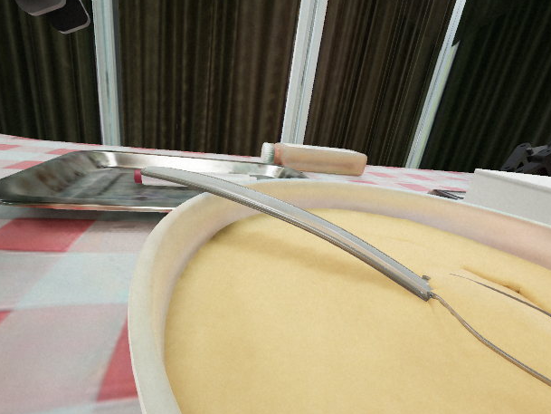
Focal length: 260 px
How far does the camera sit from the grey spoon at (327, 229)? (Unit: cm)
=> Measured from the camera, the grey spoon at (327, 229) is 6.1 cm away.
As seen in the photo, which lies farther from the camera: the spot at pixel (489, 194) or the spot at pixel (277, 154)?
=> Checking the spot at pixel (489, 194) against the spot at pixel (277, 154), the farther from the camera turns out to be the spot at pixel (277, 154).
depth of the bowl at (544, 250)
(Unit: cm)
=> The image puts the bowl at (544, 250) at a depth of 8.6 cm.
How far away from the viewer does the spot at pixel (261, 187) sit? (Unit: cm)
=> Measured from the camera, the spot at pixel (261, 187) is 9.1 cm away.
